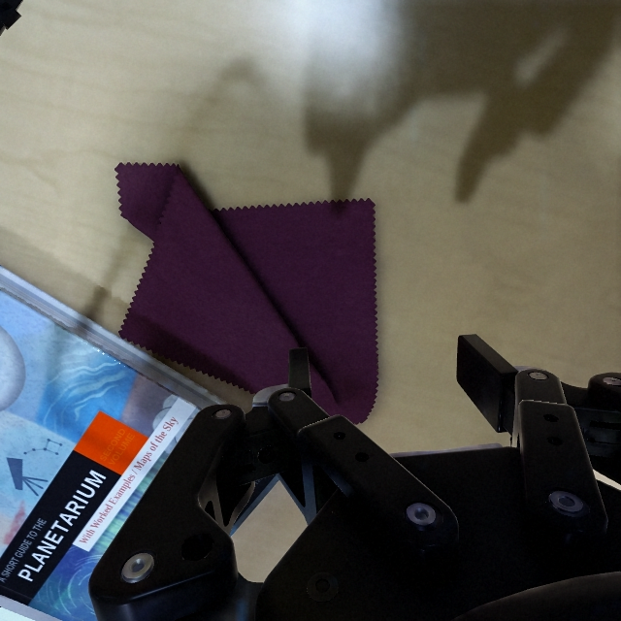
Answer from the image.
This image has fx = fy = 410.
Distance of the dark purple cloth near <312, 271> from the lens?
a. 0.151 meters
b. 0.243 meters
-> b.
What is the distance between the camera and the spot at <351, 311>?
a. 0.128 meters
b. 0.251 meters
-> b.
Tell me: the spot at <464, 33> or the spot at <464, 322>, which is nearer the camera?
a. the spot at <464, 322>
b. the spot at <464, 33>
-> b.
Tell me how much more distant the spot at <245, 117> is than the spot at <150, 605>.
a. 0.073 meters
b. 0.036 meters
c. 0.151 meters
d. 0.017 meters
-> c.
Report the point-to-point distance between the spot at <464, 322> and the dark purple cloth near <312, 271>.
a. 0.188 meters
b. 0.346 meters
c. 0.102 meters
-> c.
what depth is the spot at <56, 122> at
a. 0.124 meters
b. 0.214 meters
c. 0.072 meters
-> b.
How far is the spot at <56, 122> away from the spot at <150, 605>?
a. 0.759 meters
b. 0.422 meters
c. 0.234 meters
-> c.
